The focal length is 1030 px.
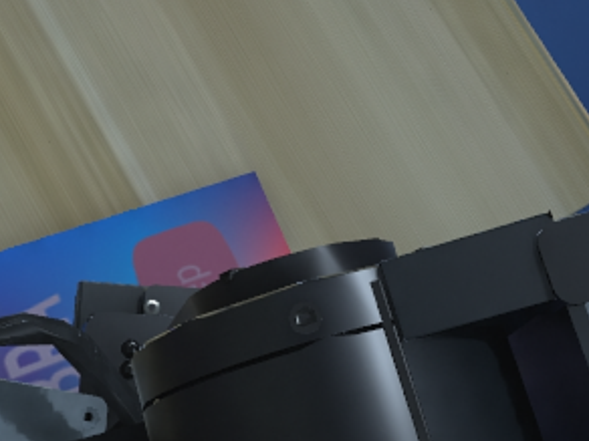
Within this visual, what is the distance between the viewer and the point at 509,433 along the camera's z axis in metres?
0.14

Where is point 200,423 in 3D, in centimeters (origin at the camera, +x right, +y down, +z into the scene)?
(-1.3, 2.8, 14.2)

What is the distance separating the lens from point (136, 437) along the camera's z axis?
0.18 m

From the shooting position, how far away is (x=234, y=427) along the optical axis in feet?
0.45

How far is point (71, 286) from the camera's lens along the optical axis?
45.4 centimetres

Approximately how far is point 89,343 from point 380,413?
13.9 cm

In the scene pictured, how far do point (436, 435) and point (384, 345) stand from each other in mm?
13

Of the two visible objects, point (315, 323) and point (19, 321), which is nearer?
point (315, 323)

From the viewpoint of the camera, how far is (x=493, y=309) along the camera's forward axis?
138mm

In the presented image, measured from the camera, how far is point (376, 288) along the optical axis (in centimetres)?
14.0

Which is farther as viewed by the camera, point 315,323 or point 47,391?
point 47,391

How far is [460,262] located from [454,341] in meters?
0.01

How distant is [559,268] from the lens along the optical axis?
0.14 m

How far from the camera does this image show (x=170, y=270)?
1.561 feet

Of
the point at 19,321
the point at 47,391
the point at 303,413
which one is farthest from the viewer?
the point at 47,391

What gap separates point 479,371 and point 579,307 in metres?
0.02

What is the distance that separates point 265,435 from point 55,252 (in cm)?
33.6

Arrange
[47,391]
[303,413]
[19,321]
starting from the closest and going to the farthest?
[303,413] → [19,321] → [47,391]

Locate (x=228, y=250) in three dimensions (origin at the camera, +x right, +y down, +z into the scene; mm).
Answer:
(-31, 14, 491)

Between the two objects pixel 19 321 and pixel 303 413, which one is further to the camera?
pixel 19 321

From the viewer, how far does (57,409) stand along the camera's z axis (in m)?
0.29

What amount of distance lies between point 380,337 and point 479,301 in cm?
1.4

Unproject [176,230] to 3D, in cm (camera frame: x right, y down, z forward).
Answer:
(-5.5, 0.5, 48.4)
